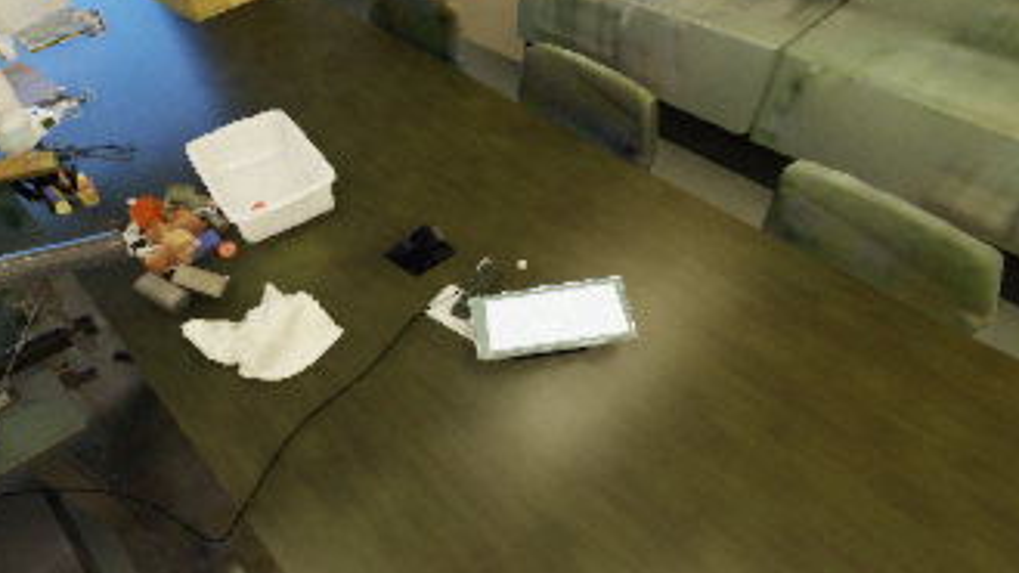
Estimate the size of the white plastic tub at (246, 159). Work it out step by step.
True size ≈ 27.2 cm
Opposite edges: (213, 196), (319, 149)
Size in the image = √((319 - 213)² + (196 - 149)²) = 116 px
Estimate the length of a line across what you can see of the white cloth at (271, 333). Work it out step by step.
True size ≈ 23.3 cm
Opposite edges: (216, 359), (324, 310)
Size in the image = √((324 - 216)² + (359 - 310)²) = 119 px
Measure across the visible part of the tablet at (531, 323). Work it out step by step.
True size ≈ 29.5 cm
Opposite edges: (474, 332), (628, 309)
Size in the image = √((628 - 474)² + (332 - 309)²) = 156 px
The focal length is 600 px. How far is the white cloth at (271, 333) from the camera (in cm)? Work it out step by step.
Distance from the camera = focal length · true size / size in the image = 600 · 23.3 / 119 = 117.5 cm
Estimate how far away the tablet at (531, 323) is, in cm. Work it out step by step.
Distance from the camera = focal length · true size / size in the image = 600 · 29.5 / 156 = 113.5 cm
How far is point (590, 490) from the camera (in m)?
0.99
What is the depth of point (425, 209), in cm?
144.8
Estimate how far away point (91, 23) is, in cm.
208.0
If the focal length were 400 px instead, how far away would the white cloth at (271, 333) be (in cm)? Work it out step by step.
Distance from the camera = focal length · true size / size in the image = 400 · 23.3 / 119 = 78.3 cm
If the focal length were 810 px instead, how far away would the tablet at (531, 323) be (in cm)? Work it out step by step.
Distance from the camera = focal length · true size / size in the image = 810 · 29.5 / 156 = 153.2 cm
